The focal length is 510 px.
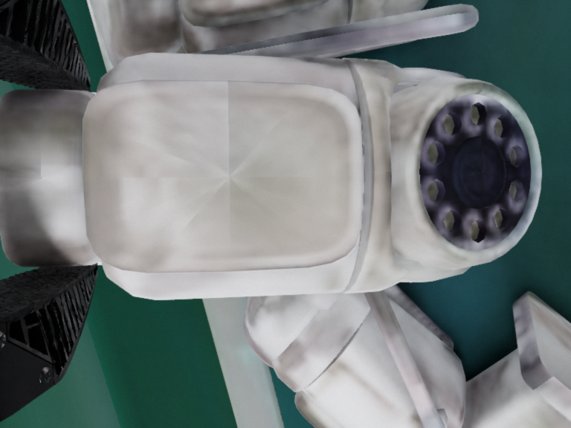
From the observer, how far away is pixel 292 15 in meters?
0.242

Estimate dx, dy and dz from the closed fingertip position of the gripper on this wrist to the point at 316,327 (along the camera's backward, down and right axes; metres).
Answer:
(-0.091, 0.077, 0.092)

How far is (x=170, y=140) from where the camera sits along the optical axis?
0.131 metres

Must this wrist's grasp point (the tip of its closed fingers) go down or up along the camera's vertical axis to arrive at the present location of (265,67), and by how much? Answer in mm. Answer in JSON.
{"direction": "up", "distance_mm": 32}

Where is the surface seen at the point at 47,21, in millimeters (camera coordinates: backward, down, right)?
(-142, -54, -66)

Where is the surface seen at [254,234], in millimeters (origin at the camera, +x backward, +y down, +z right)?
(-136, 5, -8)

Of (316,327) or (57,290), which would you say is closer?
(57,290)

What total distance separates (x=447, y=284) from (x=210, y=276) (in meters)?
0.225

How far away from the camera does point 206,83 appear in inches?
5.21

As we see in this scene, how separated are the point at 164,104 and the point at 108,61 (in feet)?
0.729

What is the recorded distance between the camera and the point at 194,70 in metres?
0.155

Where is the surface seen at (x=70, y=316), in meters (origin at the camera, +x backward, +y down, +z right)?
(-0.158, 0.032, -0.067)

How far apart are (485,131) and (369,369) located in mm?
162

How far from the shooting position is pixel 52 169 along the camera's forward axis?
14.1 centimetres

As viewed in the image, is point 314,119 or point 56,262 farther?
point 56,262

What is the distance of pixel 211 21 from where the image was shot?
22.8 cm

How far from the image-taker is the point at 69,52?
0.525 feet

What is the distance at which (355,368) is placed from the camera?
0.278m

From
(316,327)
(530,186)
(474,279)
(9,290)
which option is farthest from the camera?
(474,279)

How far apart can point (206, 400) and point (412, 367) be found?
0.219 meters

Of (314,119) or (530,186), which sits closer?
(314,119)

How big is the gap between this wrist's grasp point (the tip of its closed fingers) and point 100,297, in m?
0.256

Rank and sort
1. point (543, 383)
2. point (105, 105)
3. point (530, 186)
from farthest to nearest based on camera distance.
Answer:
point (543, 383) → point (530, 186) → point (105, 105)

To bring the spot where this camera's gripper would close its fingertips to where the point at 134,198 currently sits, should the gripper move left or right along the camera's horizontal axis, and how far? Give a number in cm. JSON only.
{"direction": "right", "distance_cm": 3.6}

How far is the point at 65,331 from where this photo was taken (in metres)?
0.155

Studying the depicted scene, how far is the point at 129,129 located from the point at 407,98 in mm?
83

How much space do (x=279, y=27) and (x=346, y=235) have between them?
143mm
